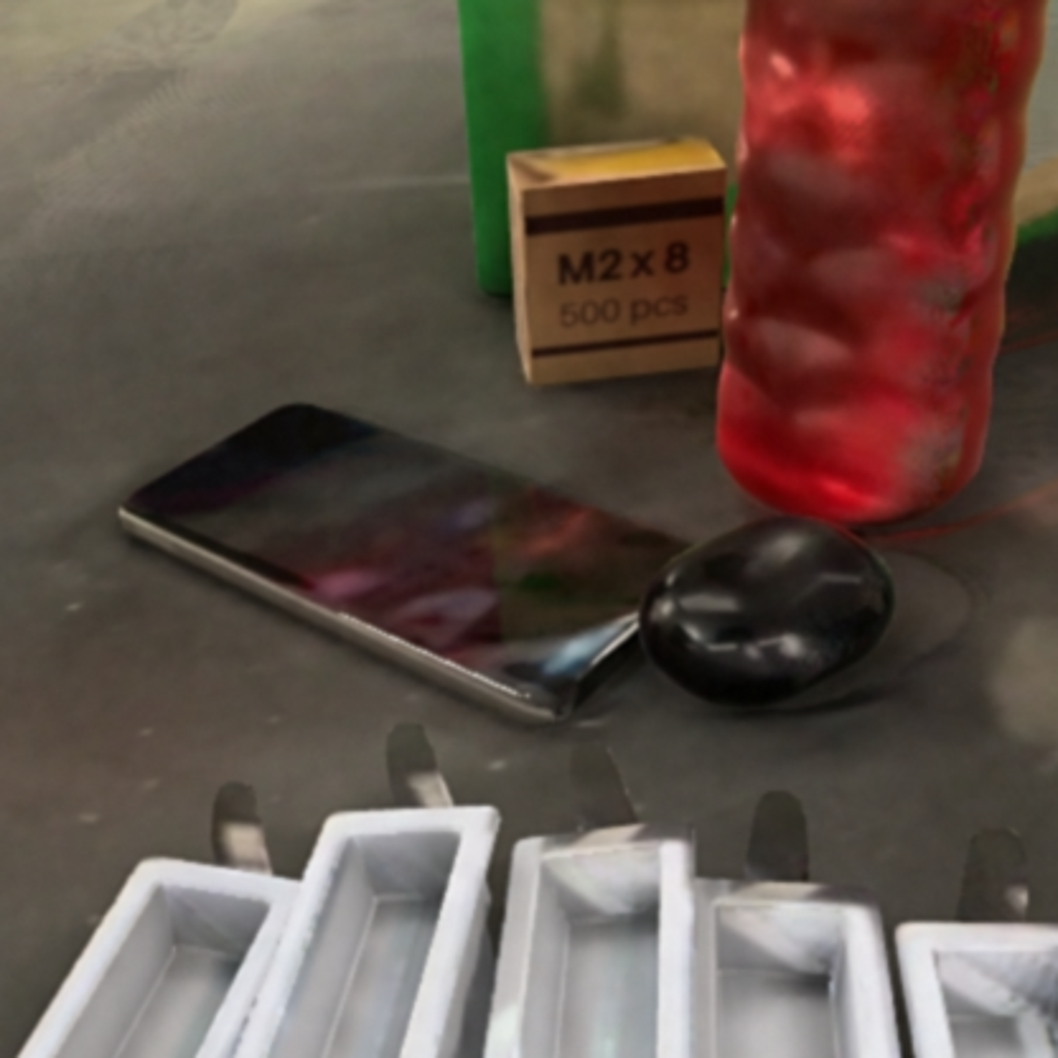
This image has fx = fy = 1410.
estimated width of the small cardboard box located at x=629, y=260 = 6.9 centimeters
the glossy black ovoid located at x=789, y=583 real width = 6.3 centimeters
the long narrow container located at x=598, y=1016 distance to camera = 24.7 centimeters
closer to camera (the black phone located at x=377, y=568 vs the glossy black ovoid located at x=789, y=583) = the glossy black ovoid
